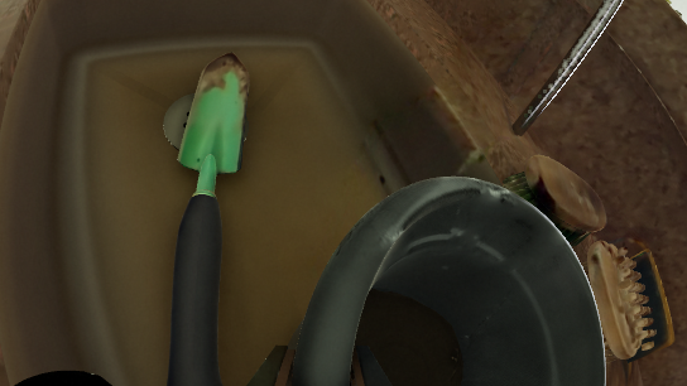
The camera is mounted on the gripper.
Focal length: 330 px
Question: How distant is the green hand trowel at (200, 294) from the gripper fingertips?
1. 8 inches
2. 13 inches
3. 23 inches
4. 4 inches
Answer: 4

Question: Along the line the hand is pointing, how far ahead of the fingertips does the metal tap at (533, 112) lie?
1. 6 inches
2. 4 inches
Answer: 1

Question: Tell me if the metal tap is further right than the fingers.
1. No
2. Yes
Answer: 2

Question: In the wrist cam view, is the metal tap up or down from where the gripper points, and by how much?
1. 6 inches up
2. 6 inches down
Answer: 1

